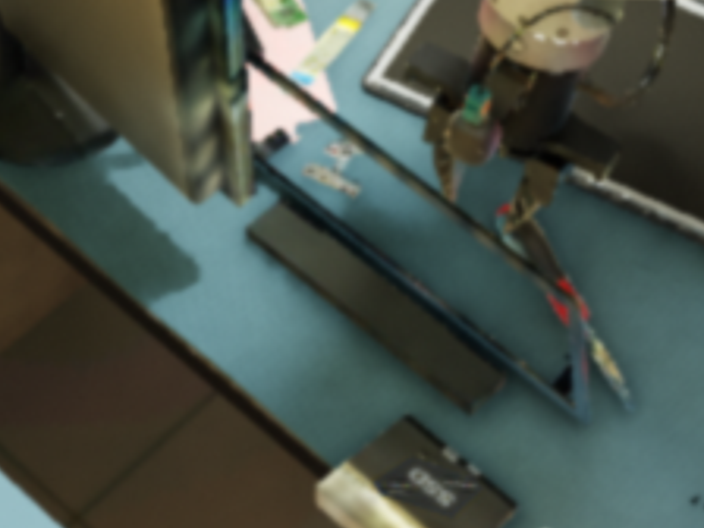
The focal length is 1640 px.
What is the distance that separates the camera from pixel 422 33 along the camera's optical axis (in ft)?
4.06

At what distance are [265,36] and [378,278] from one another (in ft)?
0.76

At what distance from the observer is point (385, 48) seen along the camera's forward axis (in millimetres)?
1230

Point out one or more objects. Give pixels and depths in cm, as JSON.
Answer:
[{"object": "black monitor", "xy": [67, 33], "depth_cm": 104.1}, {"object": "black laptop battery", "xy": [463, 388], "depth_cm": 107.2}]

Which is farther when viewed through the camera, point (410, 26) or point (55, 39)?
point (410, 26)

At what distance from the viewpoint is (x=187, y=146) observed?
100.4 centimetres

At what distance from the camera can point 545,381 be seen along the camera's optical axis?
107.1 cm

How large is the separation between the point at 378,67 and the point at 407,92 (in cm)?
3.5

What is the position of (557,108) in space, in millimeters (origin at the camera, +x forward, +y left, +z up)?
(982, -123, 93)

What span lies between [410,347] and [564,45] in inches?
9.85

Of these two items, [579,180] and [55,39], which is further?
[579,180]

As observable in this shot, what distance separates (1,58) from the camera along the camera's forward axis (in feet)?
3.77

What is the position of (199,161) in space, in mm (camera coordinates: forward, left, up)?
(1021, 93, 62)

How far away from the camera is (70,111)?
119.1cm

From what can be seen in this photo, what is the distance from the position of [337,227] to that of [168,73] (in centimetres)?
23.2

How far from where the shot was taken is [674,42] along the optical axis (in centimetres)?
124.0

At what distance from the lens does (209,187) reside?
105.1 centimetres
